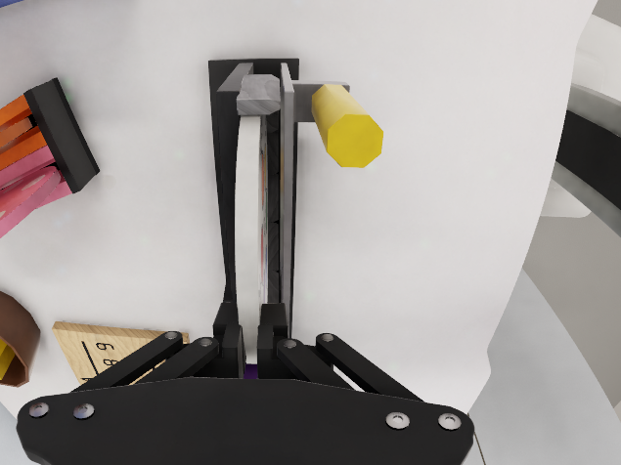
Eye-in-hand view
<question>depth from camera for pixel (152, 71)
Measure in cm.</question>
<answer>16.9 cm</answer>
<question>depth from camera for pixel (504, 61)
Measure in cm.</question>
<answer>17.9 cm</answer>
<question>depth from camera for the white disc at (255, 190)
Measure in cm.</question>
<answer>9.6 cm</answer>
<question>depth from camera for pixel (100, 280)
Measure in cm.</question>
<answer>23.6 cm</answer>
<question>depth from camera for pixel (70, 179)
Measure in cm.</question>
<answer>16.5 cm</answer>
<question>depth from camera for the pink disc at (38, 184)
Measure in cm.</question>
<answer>14.2 cm</answer>
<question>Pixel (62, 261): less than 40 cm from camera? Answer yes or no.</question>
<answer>yes</answer>
